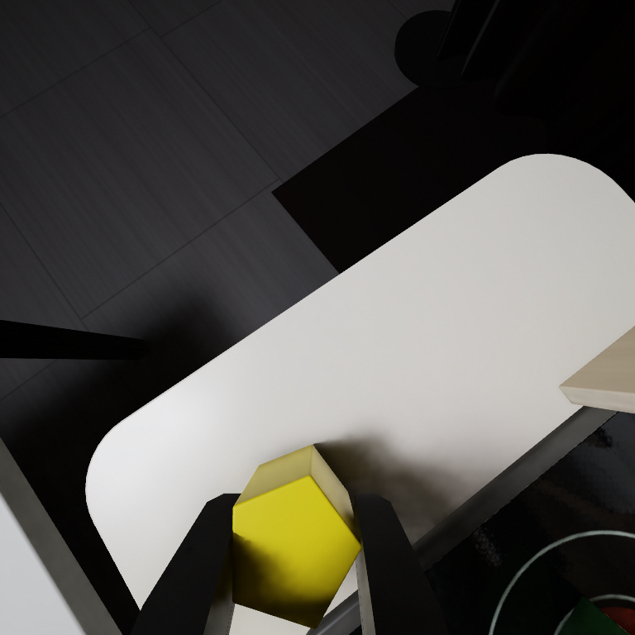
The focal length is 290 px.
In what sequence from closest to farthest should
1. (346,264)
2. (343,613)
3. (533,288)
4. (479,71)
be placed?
(343,613) < (533,288) < (346,264) < (479,71)

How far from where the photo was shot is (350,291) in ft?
0.46

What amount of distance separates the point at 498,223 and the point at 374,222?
62.6 cm

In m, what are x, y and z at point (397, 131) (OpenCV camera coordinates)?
(0.215, -0.499, 0.779)

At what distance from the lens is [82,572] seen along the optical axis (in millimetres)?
238

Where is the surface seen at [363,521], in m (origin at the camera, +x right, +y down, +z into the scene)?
(0.014, 0.063, 0.089)

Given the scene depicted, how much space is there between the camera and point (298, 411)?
130mm

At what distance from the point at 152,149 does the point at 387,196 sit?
0.63 m

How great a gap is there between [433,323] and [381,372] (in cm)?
3.4

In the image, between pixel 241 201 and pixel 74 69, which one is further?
pixel 74 69

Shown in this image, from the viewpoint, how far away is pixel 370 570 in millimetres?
76

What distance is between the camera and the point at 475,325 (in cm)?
13.8

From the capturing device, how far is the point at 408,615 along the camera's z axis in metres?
0.07

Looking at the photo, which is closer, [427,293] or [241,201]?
[427,293]

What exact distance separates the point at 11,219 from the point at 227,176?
550mm

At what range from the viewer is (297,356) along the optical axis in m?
0.13

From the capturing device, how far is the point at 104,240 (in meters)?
0.73
